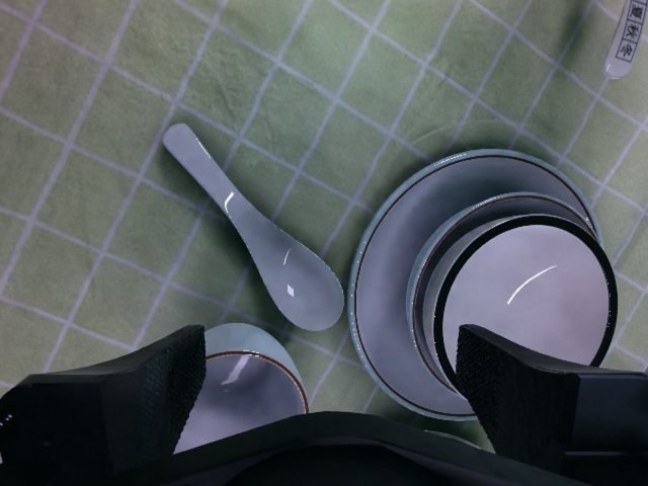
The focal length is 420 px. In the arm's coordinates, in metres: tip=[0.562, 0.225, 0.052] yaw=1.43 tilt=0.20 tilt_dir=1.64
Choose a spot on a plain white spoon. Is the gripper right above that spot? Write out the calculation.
Plain white spoon: at (315, 306)
Spot straight below the gripper: (297, 283)
Error right in the picture ≈ 0.009 m
Error up in the picture ≈ -0.011 m
Picture right, in the arm's axes = (cos(yaw), sin(yaw)) = (cos(1.43), sin(1.43)) = (0.140, 0.990)
Picture up, in the arm's axes = (-sin(yaw), cos(yaw)) = (-0.990, 0.140)
Move = error right × picture right + error up × picture up = 0.009 × (0.140, 0.990) + (-0.011) × (-0.990, 0.140) = (0.012, 0.007) m
Goal = tip + move = (0.562, 0.225) + (0.012, 0.007) = (0.574, 0.232) m
Length of the move = √(0.012² + 0.007²) = 0.014 m
Lined up (within 0.02 m)? 0.014 < 0.02, so yes
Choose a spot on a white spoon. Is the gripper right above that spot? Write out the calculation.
White spoon: at (619, 65)
Spot straight below the gripper: (297, 283)
Error right in the picture ≈ 0.174 m
Error up in the picture ≈ 0.127 m
Picture right, in the arm's axes = (cos(yaw), sin(yaw)) = (cos(1.43), sin(1.43)) = (0.140, 0.990)
Picture up, in the arm's axes = (-sin(yaw), cos(yaw)) = (-0.990, 0.140)
Move = error right × picture right + error up × picture up = 0.174 × (0.140, 0.990) + 0.127 × (-0.990, 0.140) = (-0.101, 0.190) m
Goal = tip + move = (0.562, 0.225) + (-0.101, 0.190) = (0.461, 0.415) m
Length of the move = √((-0.101)² + 0.190²) = 0.215 m
Lined up (within 0.02 m)? 0.215 ≥ 0.02, so no
